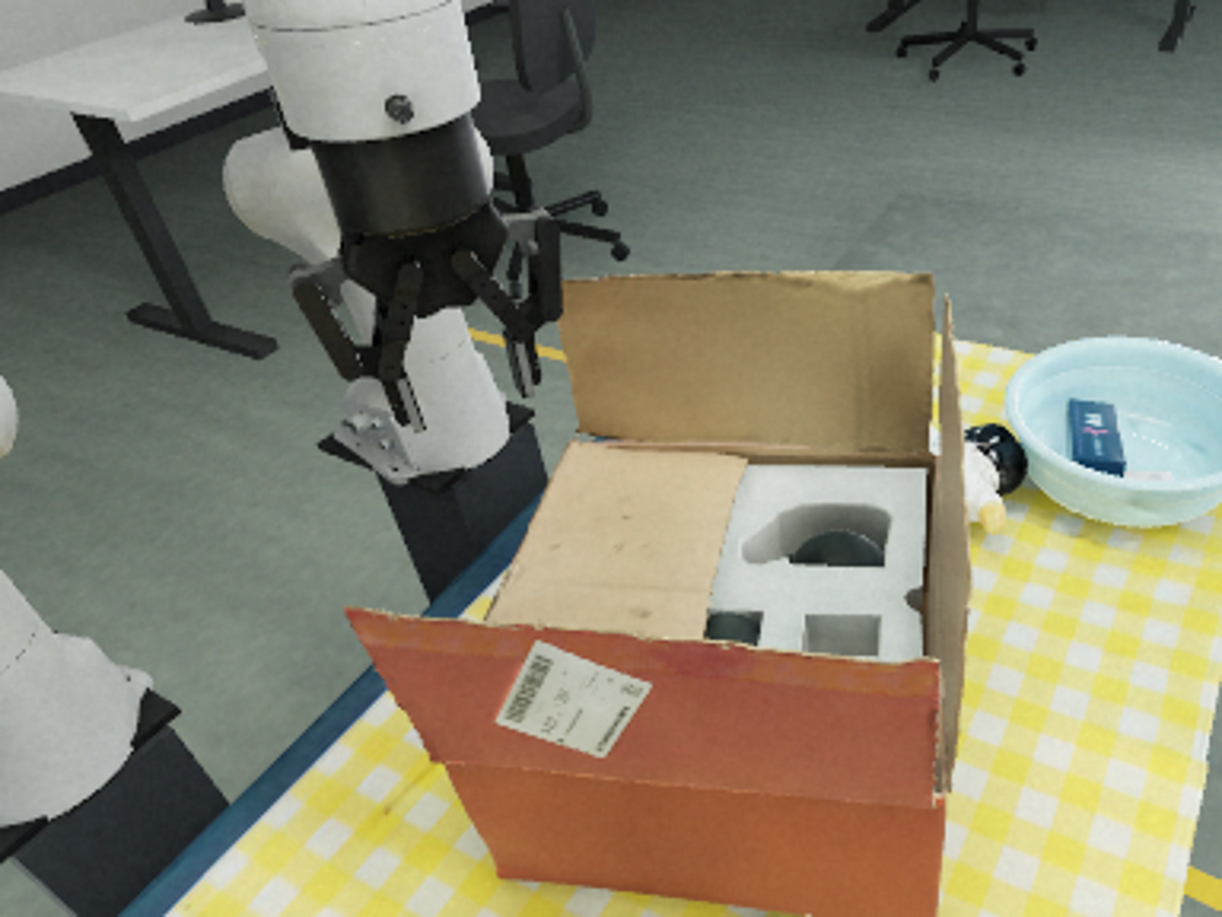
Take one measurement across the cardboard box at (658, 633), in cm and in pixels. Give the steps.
Actual size ≈ 46.9 cm
Edge pixels: (658, 273), (658, 897)
Size in pixels = 897 − 273 = 624 px
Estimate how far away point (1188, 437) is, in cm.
105.1
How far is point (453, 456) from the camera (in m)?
1.11
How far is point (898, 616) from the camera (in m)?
0.68
